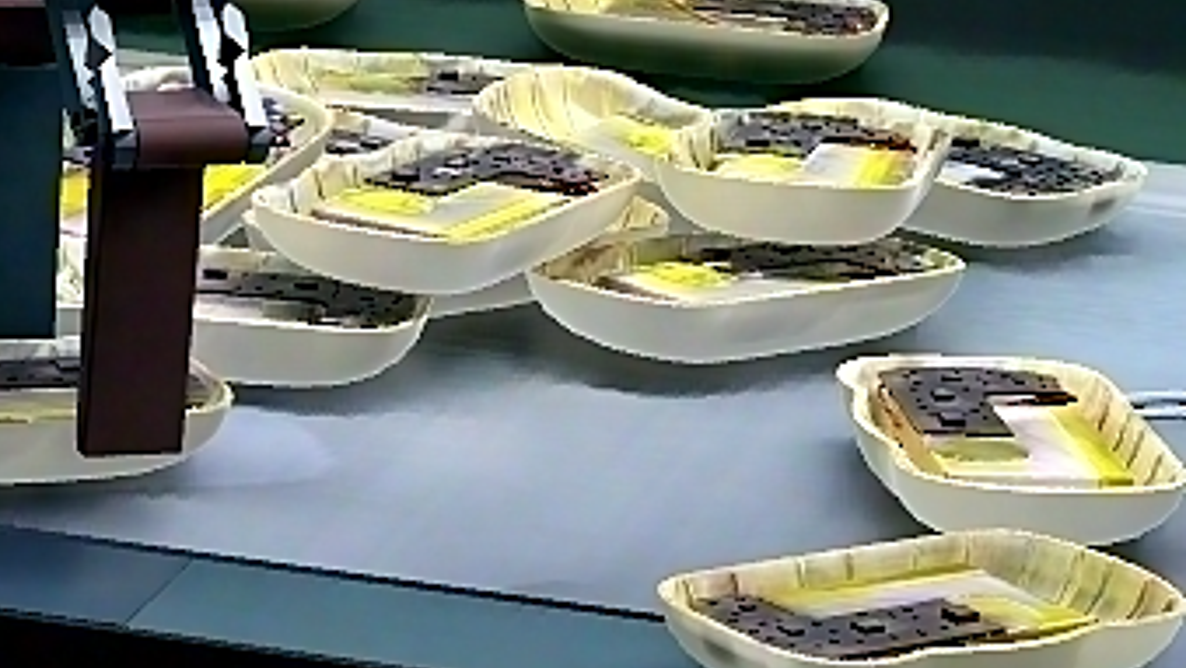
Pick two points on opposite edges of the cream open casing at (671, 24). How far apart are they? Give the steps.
Actual span ≈ 9.4 cm
Edge pixels: (525, 11), (877, 43)
Span in pixels = √((877 − 525)² + (43 − 11)²) = 353 px
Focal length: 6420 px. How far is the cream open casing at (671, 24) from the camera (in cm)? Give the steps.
Distance = focal length × actual span ÷ span in pixels = 6420 × 9.4 ÷ 353 = 171.0 cm
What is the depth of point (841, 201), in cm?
140.8
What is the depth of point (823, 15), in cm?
172.6
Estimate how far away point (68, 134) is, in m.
1.480
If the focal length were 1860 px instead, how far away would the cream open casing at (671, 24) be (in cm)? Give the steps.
Distance = focal length × actual span ÷ span in pixels = 1860 × 9.4 ÷ 353 = 49.5 cm
